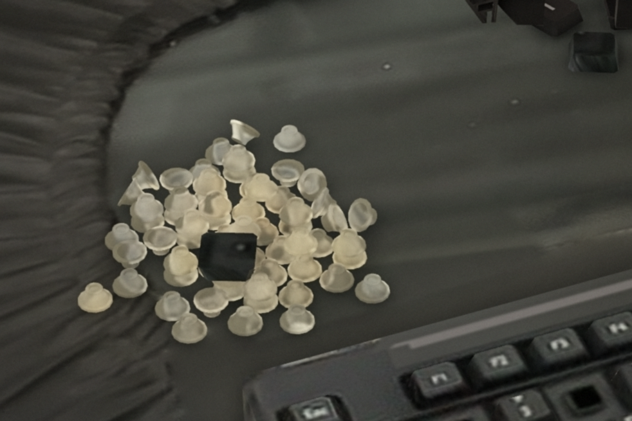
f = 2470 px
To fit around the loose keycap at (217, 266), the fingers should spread 17mm.
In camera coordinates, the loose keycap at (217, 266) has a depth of 752mm.
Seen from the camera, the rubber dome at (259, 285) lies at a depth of 756mm.
